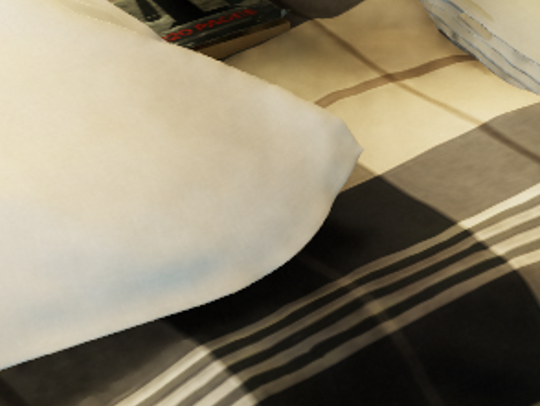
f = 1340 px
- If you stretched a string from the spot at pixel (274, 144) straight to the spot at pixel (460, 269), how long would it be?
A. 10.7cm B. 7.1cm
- A. 10.7cm
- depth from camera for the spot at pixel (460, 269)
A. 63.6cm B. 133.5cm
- A. 63.6cm
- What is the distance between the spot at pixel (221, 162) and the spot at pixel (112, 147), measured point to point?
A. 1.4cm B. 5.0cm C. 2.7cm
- B. 5.0cm
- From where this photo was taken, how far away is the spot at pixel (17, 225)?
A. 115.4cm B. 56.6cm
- B. 56.6cm
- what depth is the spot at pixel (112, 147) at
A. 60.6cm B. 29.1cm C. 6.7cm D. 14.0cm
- A. 60.6cm
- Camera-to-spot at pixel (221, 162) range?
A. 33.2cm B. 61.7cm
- B. 61.7cm
